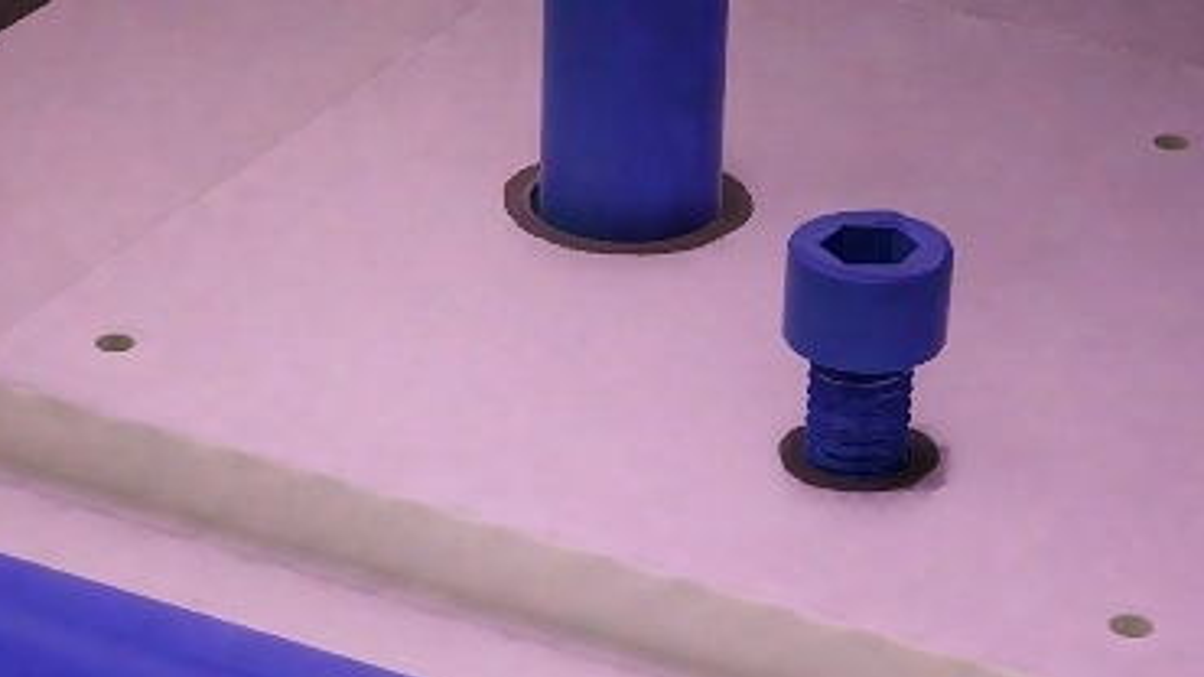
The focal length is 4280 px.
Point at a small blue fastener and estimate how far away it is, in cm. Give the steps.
Location: (847, 304)
Endpoints: (855, 478), (872, 208)
Span in pixels = sqrt((872 - 855)**2 + (478 - 208)**2) = 271 px
True span ~ 2.1 cm
Distance = focal length * true span / span in pixels = 4280 * 2.1 / 271 = 33.2 cm
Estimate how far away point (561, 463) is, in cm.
33.8
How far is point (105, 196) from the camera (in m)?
0.399
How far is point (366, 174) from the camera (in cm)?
38.3
